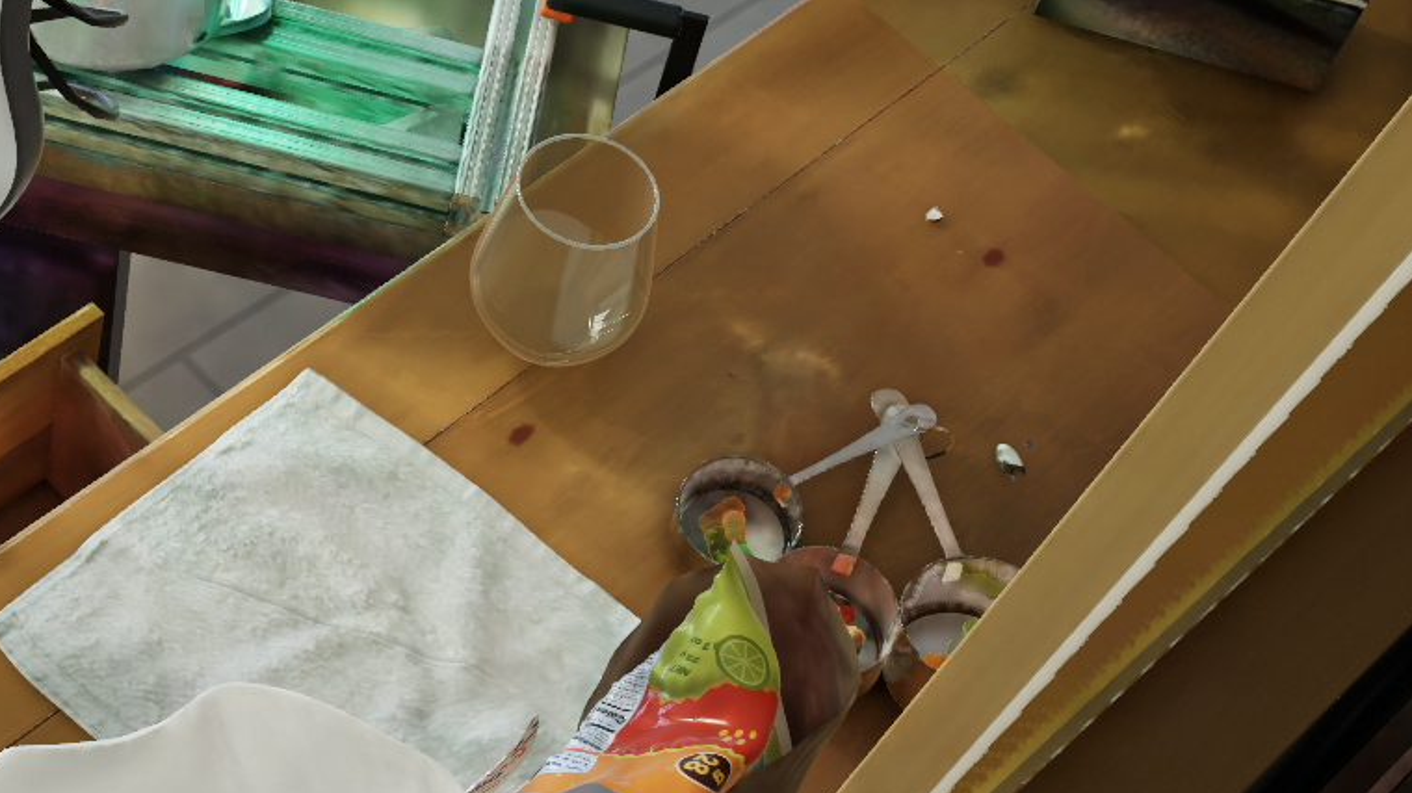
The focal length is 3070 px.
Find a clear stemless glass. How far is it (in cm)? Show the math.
Pixel: (563, 192)
Endpoints: (520, 358), (626, 146)
Size in pixels = sqrt((626 - 520)^2 + (358 - 146)^2) = 237 px
Physical size: about 11.5 cm
Depth = focal length * physical size / size in pixels = 3070 * 11.5 / 237 = 149.0 cm
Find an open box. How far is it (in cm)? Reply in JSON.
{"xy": [1240, 6], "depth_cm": 170.5}
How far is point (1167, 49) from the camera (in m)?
1.741
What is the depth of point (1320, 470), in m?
1.374
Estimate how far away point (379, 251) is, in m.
1.714
